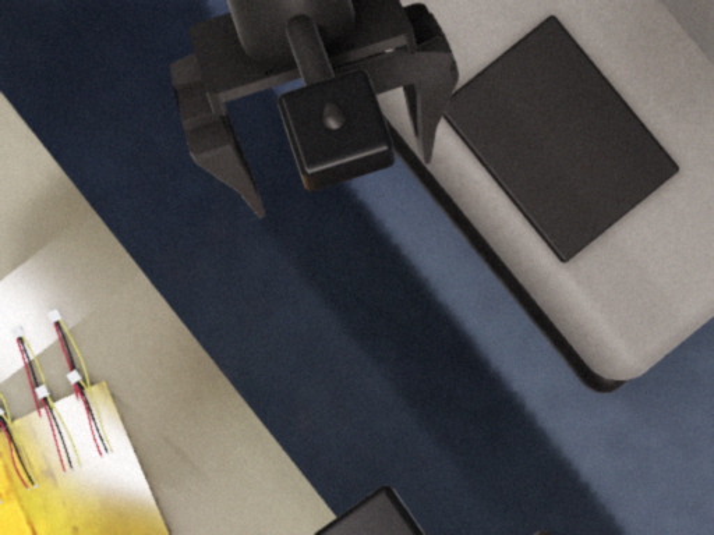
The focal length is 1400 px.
The camera is separated from the yellow rectangular panel @ x=96, y=473 by 820mm.
The direct distance between point x=211, y=502 and the yellow rectangular panel @ x=96, y=473 works out to 69mm.
In this image, the depth of point x=667, y=35 is roughly 1394mm.
When point x=211, y=502 and point x=439, y=29 are compared by camera distance, the farther is point x=211, y=502.
Measured from the camera, point x=69, y=376 is 820mm away.
The distance from the camera to point x=324, y=460 is 1570mm.
From the viewpoint of this photo, point x=229, y=124 is 727mm away.
The z-distance from the camera to point x=689, y=134 is 1389mm.
